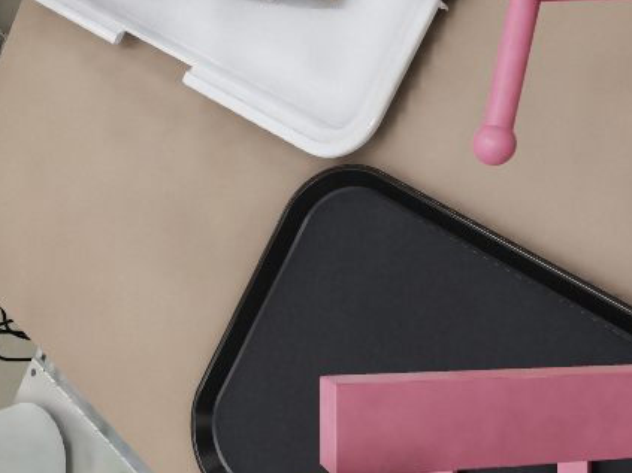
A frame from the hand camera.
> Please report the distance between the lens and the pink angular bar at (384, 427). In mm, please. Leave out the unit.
124
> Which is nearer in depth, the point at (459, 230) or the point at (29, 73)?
point at (459, 230)
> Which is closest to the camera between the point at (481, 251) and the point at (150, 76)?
point at (481, 251)
